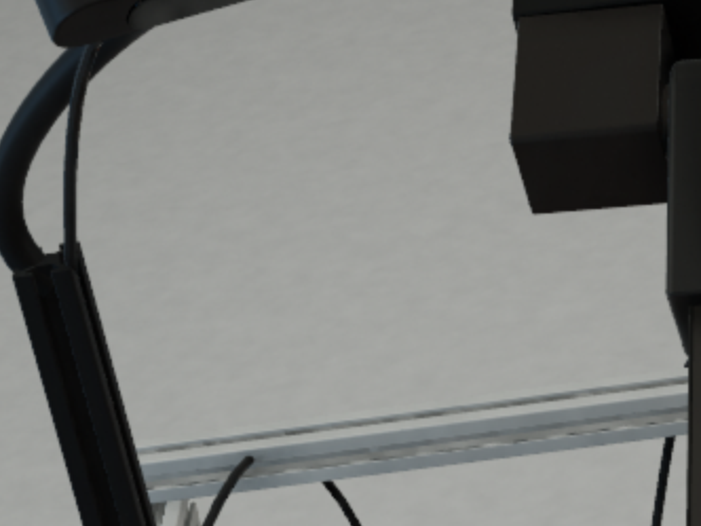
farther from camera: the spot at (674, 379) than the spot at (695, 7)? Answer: Yes
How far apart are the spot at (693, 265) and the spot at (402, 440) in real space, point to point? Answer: About 0.65 m
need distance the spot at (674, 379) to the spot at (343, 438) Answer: About 0.13 m
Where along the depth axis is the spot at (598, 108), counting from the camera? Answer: About 0.80 m
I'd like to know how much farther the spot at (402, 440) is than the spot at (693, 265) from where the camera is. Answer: About 0.65 m
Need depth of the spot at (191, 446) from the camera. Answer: About 1.44 m
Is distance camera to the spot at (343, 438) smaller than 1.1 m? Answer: No
